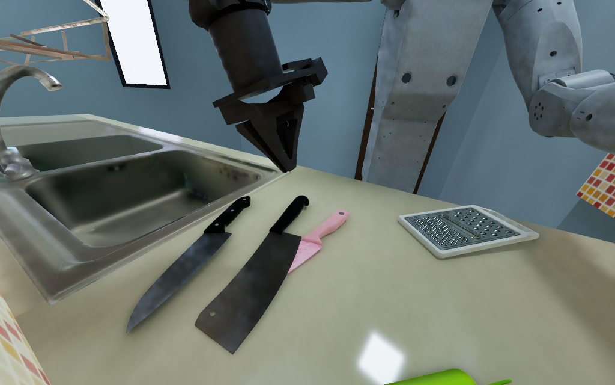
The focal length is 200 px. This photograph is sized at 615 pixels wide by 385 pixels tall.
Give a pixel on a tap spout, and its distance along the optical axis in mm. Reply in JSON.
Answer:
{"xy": [8, 74], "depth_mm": 390}

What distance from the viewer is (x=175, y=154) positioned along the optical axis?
0.75 meters

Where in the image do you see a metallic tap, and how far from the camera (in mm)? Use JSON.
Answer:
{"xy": [27, 169], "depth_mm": 480}

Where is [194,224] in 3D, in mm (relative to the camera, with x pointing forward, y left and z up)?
(355, 205, -57)

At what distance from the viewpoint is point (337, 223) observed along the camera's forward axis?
1.185ft

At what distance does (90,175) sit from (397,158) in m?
0.97

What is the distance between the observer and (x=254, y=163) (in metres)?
0.66

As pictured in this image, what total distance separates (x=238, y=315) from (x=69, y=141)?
1.09 m

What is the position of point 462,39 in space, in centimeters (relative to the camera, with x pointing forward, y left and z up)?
(49.5, -39.4, 38.8)

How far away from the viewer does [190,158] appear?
29.31 inches

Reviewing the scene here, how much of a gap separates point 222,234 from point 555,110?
2.173ft

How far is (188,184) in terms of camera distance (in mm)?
797

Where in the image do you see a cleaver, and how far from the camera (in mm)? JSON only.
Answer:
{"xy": [274, 263], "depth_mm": 282}

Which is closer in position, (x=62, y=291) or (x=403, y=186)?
(x=62, y=291)

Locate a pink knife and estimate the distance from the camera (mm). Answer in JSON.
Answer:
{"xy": [309, 246], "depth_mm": 315}

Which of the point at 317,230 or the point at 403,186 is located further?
the point at 403,186

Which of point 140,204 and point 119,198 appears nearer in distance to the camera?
point 119,198

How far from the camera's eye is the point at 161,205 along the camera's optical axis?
73.2cm

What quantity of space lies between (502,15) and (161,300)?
96.1 cm

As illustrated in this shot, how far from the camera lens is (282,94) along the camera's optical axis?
21.9cm

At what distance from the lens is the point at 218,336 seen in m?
0.20
